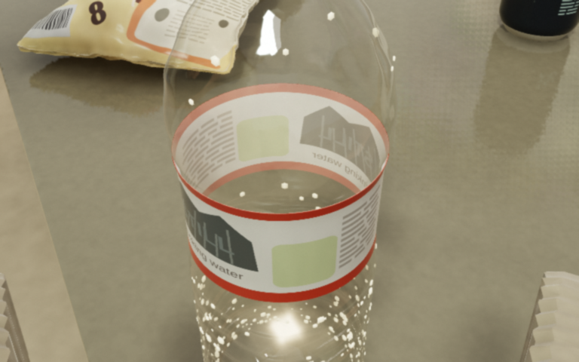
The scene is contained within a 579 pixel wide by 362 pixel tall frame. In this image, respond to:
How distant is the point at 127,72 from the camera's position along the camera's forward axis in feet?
1.540

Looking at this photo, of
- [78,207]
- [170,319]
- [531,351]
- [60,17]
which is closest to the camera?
[531,351]

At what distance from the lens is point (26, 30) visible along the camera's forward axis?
525mm

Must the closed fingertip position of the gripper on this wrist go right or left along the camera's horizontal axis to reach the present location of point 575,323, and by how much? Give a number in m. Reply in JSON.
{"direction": "right", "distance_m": 0.059}

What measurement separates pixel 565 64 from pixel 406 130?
165mm

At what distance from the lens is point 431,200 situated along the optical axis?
1.159 feet

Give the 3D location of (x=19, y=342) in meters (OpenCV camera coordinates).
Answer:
(-0.063, 0.037, 0.139)

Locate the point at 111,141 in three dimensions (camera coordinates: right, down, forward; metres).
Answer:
(-0.118, -0.026, 0.399)

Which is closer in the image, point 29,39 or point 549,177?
point 549,177

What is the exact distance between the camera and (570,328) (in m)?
0.116

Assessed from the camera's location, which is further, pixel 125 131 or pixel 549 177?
pixel 125 131

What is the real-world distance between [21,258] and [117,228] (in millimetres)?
1255

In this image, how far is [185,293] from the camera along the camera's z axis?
30.1 centimetres

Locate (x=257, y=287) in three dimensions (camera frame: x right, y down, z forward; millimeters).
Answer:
(-9, 30, 168)

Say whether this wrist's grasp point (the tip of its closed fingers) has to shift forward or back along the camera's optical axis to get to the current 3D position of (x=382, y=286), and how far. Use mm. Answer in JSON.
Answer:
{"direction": "forward", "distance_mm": 141}

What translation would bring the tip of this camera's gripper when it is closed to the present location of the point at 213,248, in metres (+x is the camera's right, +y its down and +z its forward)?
(-0.017, -0.007, 0.004)

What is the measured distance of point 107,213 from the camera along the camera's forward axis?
346 millimetres

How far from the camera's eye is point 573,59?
18.95 inches

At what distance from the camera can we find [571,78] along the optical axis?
0.459 m

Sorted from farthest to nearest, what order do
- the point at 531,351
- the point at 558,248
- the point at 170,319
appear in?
the point at 558,248 → the point at 170,319 → the point at 531,351

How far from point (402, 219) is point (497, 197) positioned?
6.1cm

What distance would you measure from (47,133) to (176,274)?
164 millimetres

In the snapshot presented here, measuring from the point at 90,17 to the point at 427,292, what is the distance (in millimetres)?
320

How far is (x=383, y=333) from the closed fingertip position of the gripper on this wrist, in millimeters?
136

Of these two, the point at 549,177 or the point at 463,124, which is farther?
the point at 463,124

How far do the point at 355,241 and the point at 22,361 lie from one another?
88 millimetres

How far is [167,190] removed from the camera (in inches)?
14.22
